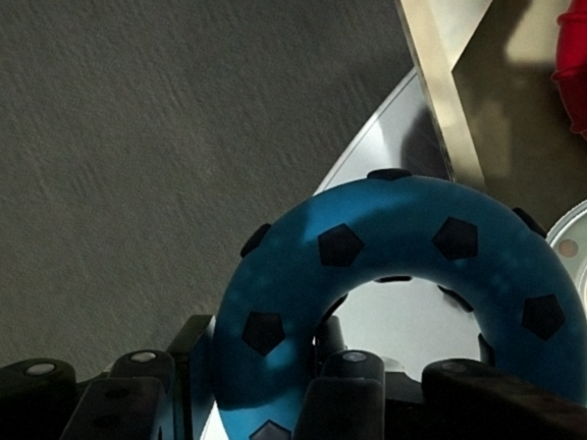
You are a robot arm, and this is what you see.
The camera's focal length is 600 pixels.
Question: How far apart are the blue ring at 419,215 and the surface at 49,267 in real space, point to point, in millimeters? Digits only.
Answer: 1480

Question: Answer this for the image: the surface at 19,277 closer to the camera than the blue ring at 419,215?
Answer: Nope.

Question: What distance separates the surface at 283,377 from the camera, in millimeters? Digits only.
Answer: 145

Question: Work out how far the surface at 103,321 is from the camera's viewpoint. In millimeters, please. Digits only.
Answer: 1472

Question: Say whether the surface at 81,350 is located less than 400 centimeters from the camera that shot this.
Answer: Yep.

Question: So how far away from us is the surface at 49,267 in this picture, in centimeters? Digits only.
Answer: 148

